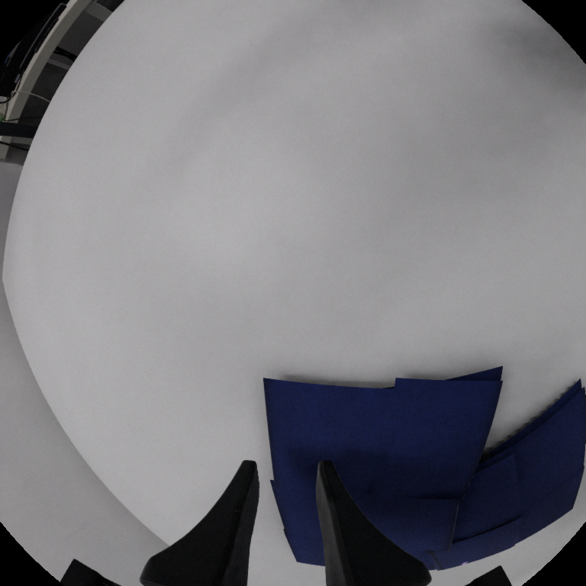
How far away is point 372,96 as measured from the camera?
0.295ft

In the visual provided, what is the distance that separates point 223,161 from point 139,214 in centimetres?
6.8

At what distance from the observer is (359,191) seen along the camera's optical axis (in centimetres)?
10.1

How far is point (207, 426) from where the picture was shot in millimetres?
152

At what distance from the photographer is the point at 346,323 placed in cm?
11.3

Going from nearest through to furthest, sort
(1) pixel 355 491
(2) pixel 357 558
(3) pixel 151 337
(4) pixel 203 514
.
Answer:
(2) pixel 357 558 < (1) pixel 355 491 < (3) pixel 151 337 < (4) pixel 203 514

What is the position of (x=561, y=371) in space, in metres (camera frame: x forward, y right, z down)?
(0.082, 0.152, 0.045)

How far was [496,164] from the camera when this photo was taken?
0.08 m

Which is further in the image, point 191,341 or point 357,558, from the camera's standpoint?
point 191,341

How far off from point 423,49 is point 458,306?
13.1 centimetres

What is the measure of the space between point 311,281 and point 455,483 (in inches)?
5.31

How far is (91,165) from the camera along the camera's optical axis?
0.480ft

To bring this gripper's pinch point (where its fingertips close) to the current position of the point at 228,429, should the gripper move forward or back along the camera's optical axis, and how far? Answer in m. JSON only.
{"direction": "forward", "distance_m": 0.047}

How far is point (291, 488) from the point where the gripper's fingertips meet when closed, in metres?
0.05

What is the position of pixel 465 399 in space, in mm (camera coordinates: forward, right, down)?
(88, 76, 47)

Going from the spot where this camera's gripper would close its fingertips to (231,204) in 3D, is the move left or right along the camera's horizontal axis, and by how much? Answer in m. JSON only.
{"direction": "left", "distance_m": 0.028}

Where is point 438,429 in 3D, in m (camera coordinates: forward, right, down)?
(0.093, 0.067, 0.063)

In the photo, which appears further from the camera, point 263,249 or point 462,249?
point 263,249

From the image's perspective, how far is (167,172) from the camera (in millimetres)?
126

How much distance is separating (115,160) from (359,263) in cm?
18.1

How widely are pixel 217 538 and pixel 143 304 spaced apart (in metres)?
0.14

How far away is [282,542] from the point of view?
0.548 feet

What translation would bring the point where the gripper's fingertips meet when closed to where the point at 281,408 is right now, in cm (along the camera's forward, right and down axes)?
(1.6, -0.3, -2.8)

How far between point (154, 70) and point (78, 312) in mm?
214

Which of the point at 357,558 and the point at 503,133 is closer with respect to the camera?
the point at 357,558

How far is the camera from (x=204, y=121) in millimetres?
114

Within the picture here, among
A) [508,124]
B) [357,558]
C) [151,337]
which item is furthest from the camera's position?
[151,337]
